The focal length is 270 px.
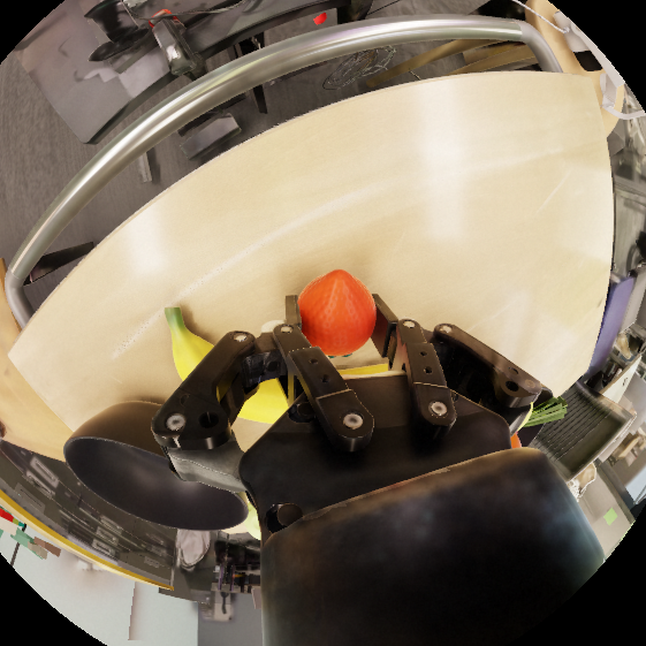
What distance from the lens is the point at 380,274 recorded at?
0.551 feet

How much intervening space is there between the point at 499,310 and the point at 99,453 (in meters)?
0.399

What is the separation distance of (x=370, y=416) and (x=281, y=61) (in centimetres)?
19.4

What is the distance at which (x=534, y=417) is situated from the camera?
7.52 inches

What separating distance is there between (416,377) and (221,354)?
0.225 feet

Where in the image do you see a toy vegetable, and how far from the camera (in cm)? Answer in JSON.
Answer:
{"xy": [556, 412], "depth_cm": 17.1}

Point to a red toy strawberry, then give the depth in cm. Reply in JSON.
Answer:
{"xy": [340, 331], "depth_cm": 12.9}

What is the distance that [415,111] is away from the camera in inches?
4.69

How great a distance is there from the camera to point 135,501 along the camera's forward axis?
196 mm

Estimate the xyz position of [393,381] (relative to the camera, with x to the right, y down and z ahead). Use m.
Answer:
(0.024, 0.020, 0.090)

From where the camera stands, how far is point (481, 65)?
1.434ft

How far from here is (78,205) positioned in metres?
0.128

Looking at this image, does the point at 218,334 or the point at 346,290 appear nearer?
the point at 346,290

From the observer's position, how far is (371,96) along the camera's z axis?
4.44 inches

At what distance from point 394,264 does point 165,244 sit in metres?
0.143

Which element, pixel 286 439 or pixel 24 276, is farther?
pixel 24 276

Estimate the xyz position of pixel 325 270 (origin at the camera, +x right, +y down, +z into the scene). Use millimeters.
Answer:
(2, -32, 161)

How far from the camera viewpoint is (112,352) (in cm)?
16.4

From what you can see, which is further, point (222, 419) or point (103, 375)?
point (103, 375)
